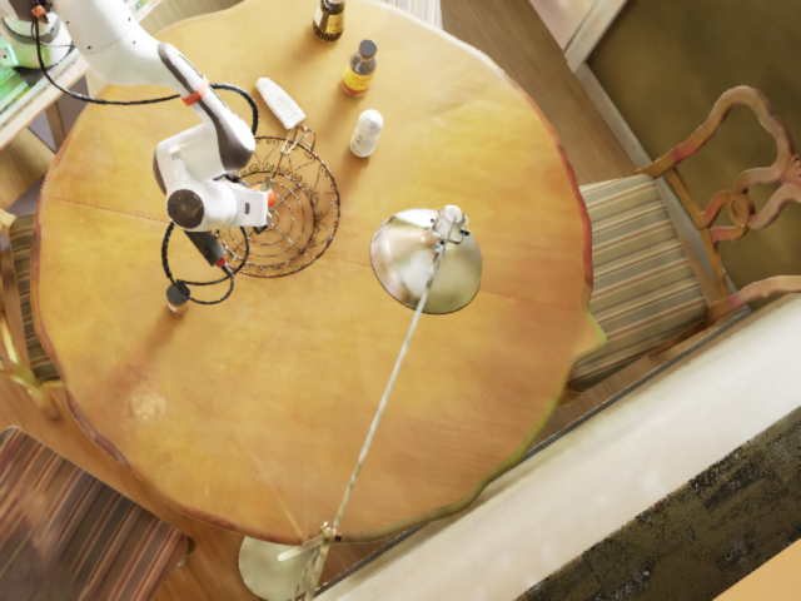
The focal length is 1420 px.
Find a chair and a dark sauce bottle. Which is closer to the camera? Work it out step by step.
Chair: at (633, 254), depth ~ 344.9 cm
Dark sauce bottle: at (331, 15), depth ~ 302.0 cm
Depths: 302.0 < 344.9
Closer to the camera: dark sauce bottle
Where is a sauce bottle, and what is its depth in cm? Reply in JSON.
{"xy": [364, 71], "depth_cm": 300.7}
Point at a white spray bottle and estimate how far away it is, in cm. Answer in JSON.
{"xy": [372, 118], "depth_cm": 291.4}
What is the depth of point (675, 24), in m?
3.45
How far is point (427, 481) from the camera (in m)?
2.98
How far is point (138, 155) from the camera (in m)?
3.04
